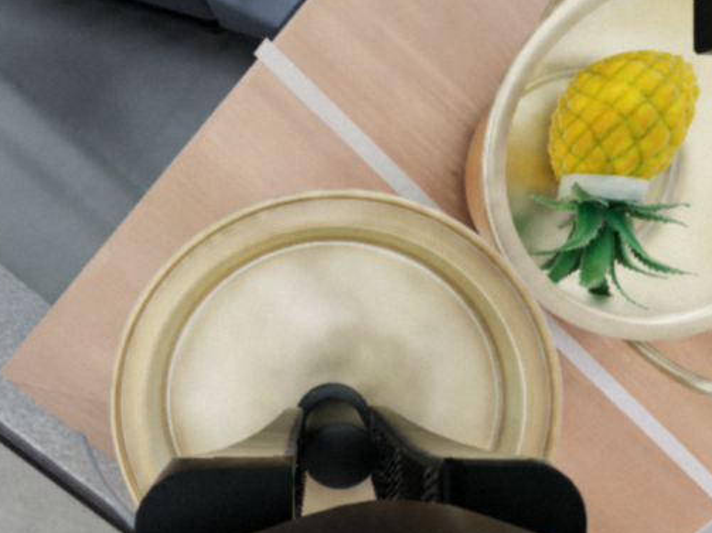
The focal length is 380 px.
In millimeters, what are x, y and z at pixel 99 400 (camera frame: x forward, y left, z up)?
(231, 175, -91)

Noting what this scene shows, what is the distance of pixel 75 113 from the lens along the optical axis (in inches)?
33.44

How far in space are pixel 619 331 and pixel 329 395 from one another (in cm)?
14.6

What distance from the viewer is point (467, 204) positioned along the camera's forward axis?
0.789ft

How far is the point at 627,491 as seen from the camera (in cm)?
29.3

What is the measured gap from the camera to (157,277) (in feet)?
0.41

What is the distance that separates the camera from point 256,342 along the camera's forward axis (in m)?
0.13

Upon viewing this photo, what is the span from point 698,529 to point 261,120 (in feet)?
1.38

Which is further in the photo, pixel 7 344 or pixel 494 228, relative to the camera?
pixel 7 344

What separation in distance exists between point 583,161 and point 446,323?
0.12 m

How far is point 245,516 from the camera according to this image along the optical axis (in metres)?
0.06

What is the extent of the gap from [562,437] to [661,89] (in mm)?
217

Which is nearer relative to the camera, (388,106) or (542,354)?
(542,354)

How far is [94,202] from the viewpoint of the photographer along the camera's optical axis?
1.925 ft

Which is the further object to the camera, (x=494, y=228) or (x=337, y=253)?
(x=494, y=228)

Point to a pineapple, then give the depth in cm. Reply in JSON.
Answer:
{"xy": [647, 120], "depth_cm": 19.2}

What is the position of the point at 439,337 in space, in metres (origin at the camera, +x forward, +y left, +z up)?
(0.145, -0.029, -0.027)

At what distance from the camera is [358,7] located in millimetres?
224
